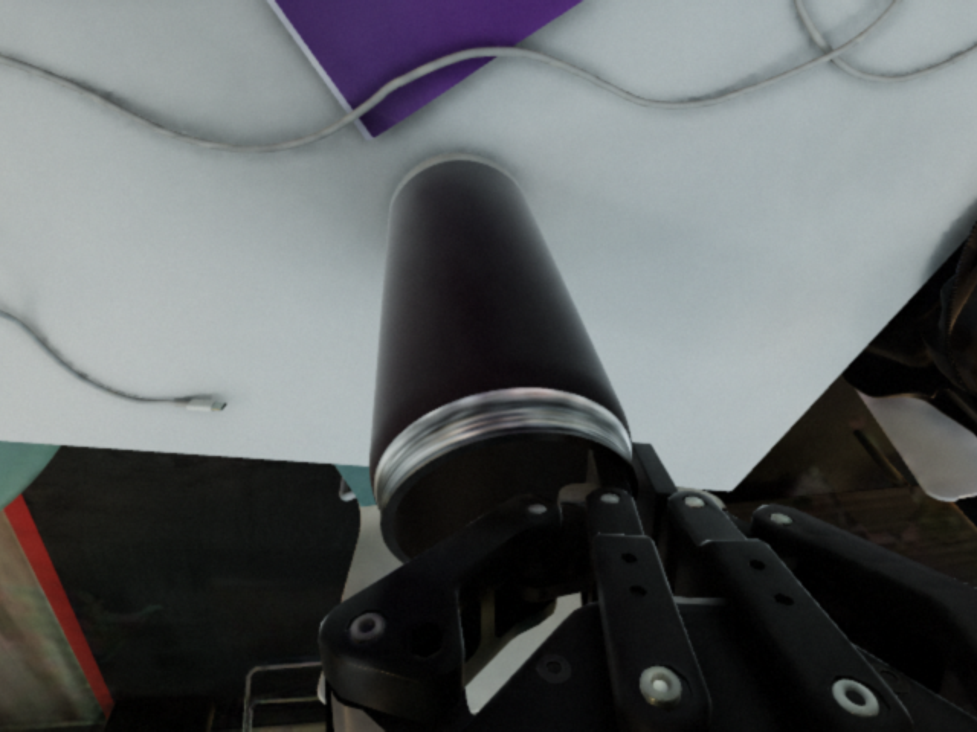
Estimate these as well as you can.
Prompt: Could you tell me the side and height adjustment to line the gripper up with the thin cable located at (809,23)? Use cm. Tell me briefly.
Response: The offset is 11.8 cm right and 18.6 cm up.

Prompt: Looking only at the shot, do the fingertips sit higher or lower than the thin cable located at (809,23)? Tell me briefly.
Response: In the shot, the fingertips appear lower than the thin cable located at (809,23).

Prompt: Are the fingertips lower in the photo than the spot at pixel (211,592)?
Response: No.

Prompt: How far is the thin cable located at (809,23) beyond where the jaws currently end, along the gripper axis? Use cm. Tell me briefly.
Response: Close to 14.9 cm.

